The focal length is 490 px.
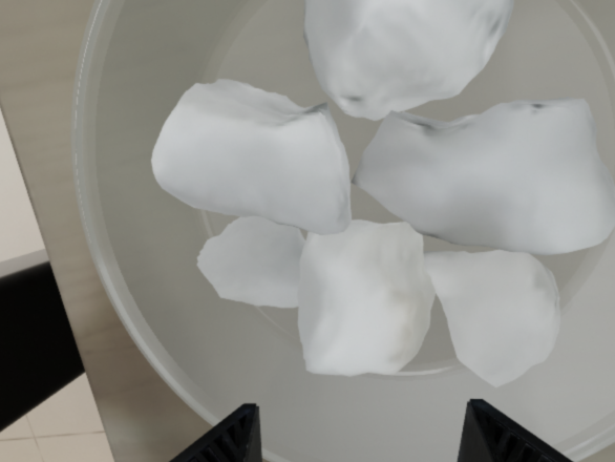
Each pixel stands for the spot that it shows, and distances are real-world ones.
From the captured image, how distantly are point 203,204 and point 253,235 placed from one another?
1.6 centimetres

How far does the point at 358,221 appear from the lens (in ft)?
0.48

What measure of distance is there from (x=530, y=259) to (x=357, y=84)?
0.07 meters

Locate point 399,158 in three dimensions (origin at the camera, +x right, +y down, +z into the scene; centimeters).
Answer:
(2.3, -1.8, 12.3)

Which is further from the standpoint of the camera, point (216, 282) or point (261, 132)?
point (216, 282)

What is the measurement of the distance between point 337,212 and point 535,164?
1.93 inches

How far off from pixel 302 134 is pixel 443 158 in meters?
0.03

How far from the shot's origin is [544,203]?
0.12 metres

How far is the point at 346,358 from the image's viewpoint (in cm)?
12.4

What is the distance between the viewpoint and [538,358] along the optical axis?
12.7 cm

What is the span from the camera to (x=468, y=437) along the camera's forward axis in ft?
0.31

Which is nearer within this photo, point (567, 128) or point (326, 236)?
point (567, 128)

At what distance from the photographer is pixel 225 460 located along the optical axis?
0.276 ft

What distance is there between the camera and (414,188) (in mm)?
125

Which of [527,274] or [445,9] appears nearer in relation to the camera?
[445,9]

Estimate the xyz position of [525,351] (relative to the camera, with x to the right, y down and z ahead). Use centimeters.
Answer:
(5.9, 3.2, 12.7)

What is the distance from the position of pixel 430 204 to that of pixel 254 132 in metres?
0.05

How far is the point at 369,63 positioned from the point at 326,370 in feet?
0.26

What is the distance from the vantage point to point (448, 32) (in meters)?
0.11

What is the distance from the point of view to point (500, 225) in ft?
0.42

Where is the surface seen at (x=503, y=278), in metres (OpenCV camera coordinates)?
(0.054, 0.013, 0.132)
